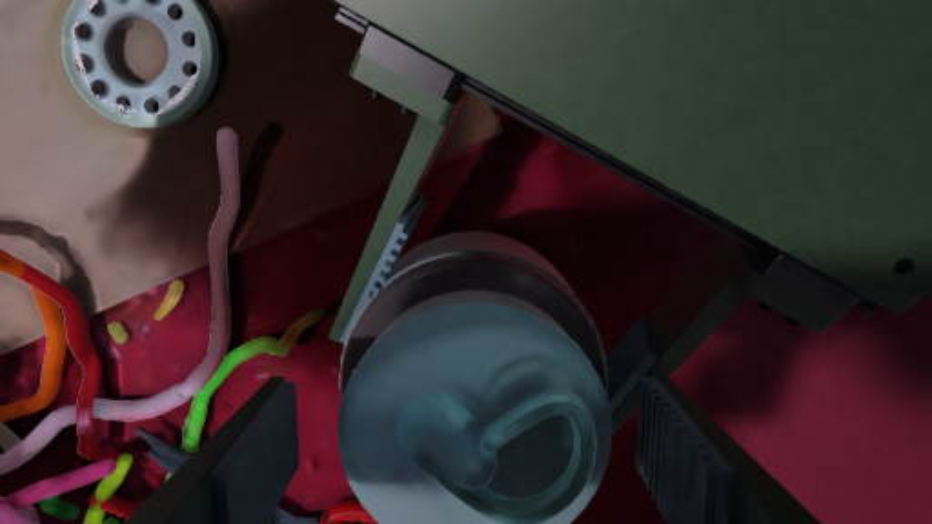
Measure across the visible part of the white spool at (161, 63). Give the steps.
True size ≈ 5.3 cm
Edges: (64, 63), (217, 63)
Size in the image = 217 - 64 = 153 px
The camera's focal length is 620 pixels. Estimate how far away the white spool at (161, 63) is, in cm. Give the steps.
Distance from the camera = focal length · true size / size in the image = 620 · 5.3 / 153 = 21.5 cm
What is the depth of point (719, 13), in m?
0.125
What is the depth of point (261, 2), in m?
0.219
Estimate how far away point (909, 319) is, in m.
0.242
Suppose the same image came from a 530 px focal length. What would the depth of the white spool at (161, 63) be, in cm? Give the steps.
Distance from the camera = focal length · true size / size in the image = 530 · 5.3 / 153 = 18.4 cm
